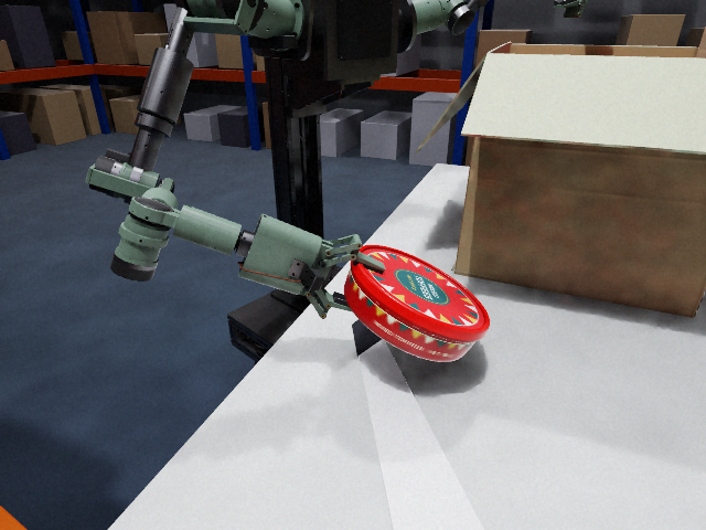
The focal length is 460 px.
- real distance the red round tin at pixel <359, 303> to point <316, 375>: 0.180m
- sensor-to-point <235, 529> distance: 0.542m
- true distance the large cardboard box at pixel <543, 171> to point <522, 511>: 0.623m
